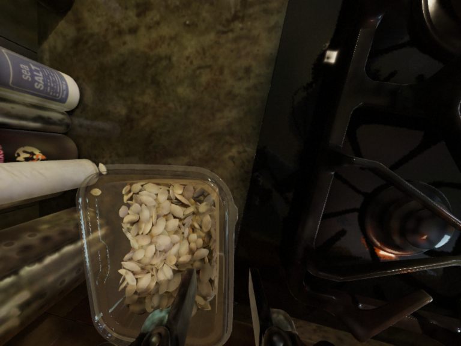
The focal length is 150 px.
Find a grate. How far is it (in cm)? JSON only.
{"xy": [367, 313], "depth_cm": 14.3}
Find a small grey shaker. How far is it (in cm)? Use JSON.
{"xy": [39, 114], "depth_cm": 16.9}
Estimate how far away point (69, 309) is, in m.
0.196
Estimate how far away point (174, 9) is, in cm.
16.9
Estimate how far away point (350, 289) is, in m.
0.189
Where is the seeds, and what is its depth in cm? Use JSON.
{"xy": [206, 254], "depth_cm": 16.1}
